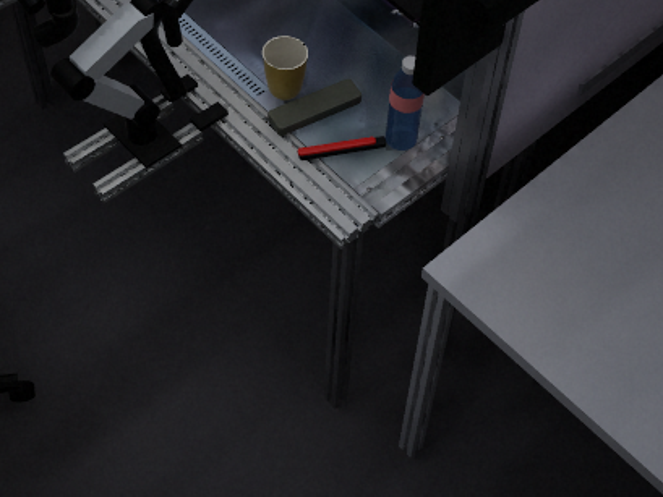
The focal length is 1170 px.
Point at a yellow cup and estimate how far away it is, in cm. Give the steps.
Position in the image: (284, 63)
Edges: (285, 36), (285, 100)
Size in the image = 100 - 36 = 64 px
Real size: about 12.0 cm
Distance = focal length * real size / size in the image = 1170 * 12.0 / 64 = 219.4 cm
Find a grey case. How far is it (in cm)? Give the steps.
Position in the image: (295, 118)
Edges: (270, 125), (358, 88)
Size in the image = sqrt((358 - 270)^2 + (125 - 88)^2) = 95 px
Real size: about 18.3 cm
Distance = focal length * real size / size in the image = 1170 * 18.3 / 95 = 225.4 cm
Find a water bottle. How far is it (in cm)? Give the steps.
Position in the image: (410, 101)
Edges: (389, 101), (422, 105)
Size in the image = sqrt((422 - 389)^2 + (105 - 101)^2) = 33 px
Real size: about 6.1 cm
Distance = focal length * real size / size in the image = 1170 * 6.1 / 33 = 216.3 cm
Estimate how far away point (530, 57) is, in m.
2.05
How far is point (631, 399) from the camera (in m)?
1.90
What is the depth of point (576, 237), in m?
2.09
